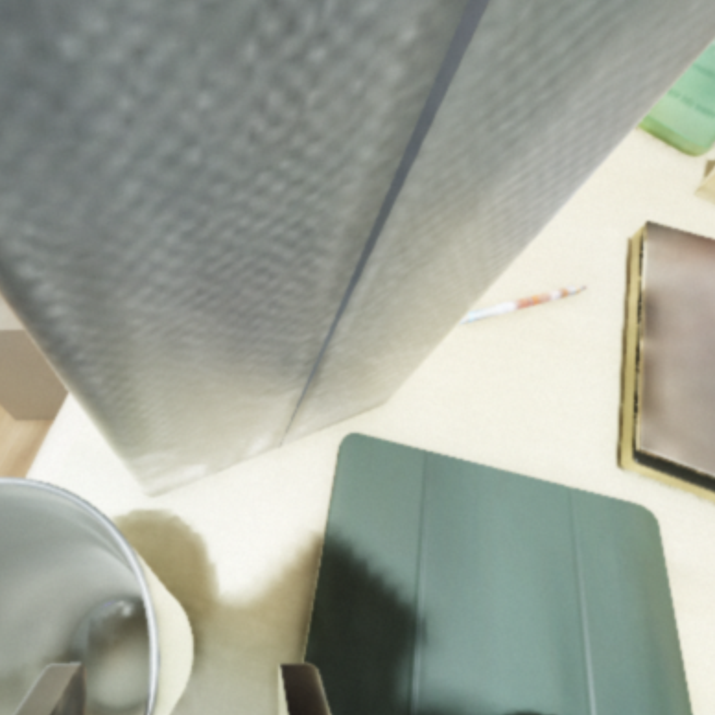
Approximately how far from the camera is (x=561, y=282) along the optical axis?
0.459 meters

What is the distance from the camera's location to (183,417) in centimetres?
18.4

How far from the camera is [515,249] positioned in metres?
0.217

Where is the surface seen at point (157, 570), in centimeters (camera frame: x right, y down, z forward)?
(-12.3, 12.7, 24.9)

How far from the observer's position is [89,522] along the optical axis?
0.336 feet

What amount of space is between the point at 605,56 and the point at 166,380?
5.77 inches

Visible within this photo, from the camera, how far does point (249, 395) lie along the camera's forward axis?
20.1 centimetres

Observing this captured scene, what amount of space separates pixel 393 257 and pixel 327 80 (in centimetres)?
7.8

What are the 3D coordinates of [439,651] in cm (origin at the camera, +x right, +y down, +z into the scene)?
(3.3, 15.6, 26.6)

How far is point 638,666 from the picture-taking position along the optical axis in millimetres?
295

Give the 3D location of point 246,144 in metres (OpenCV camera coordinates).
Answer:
(-0.025, -0.042, 0.090)

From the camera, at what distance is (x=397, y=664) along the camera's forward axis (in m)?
0.256

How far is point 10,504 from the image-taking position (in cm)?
9.8

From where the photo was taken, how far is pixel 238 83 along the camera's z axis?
79mm

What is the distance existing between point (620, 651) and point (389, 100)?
30.9cm

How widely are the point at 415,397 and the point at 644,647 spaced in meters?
0.178

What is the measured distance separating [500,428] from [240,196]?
30.1 centimetres
